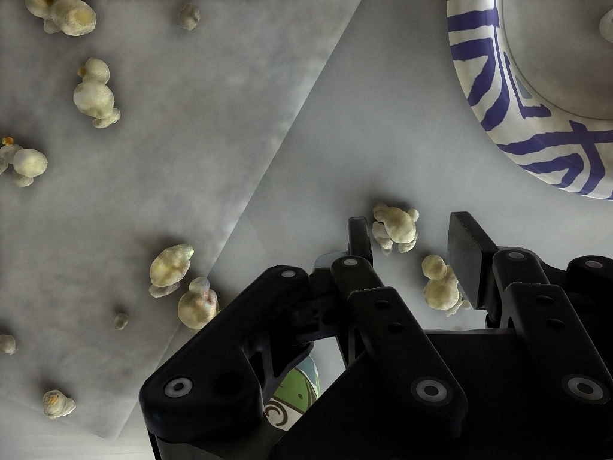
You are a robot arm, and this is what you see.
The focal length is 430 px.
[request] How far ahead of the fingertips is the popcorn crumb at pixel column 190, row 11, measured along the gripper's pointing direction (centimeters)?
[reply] 2.0
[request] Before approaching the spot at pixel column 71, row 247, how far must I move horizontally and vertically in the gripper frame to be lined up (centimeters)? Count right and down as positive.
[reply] (-15.7, 2.1)
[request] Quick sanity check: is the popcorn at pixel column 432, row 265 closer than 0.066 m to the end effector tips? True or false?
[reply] True.
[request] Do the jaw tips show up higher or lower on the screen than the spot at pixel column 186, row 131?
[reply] Lower.
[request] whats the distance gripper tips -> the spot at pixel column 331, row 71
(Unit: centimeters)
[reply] 7.4
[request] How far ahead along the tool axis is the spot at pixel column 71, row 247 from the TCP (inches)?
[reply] 1.0
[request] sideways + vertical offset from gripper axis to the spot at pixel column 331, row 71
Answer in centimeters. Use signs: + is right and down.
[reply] (-3.1, -6.1)
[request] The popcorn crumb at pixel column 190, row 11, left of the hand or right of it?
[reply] left
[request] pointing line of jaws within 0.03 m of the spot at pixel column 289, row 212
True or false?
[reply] False.
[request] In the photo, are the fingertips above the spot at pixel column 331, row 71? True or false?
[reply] False.
